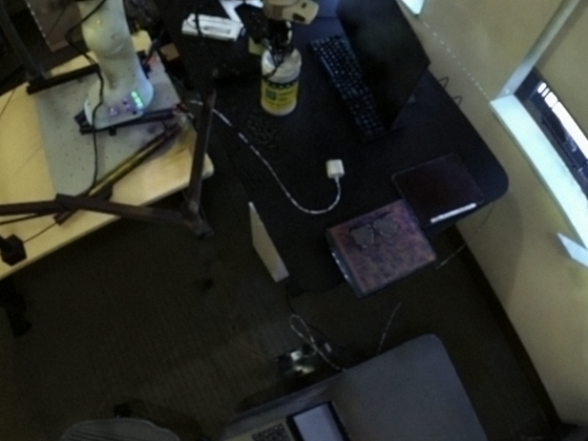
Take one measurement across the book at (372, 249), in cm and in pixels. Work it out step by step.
Actual size ≈ 24.6 cm
Edge pixels: (339, 266), (419, 226)
Size in the image = √((419 - 339)² + (266 - 226)²) = 89 px
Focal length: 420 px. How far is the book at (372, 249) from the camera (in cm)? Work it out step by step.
Distance = focal length × actual size / size in the image = 420 × 24.6 / 89 = 116.1 cm
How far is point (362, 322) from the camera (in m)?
1.777
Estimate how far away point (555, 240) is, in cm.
130.2
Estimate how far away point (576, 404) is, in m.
1.429
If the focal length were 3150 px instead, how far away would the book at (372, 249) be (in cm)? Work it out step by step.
Distance = focal length × actual size / size in the image = 3150 × 24.6 / 89 = 870.7 cm
